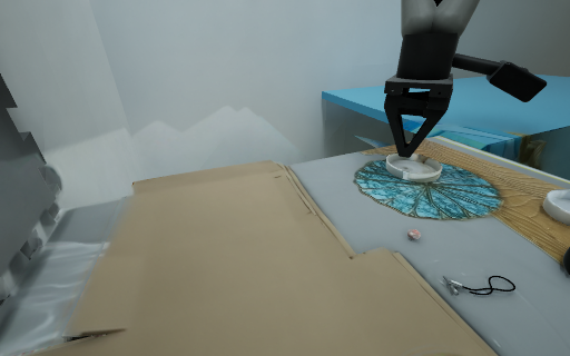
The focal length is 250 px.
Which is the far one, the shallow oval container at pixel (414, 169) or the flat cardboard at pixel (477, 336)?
The shallow oval container.

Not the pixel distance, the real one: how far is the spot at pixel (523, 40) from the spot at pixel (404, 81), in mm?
1591 mm.

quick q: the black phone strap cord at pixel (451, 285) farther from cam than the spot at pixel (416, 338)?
Yep.

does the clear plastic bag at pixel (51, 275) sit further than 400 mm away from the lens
Nope.

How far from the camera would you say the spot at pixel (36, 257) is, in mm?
219 mm.

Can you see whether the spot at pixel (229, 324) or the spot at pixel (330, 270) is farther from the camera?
The spot at pixel (330, 270).

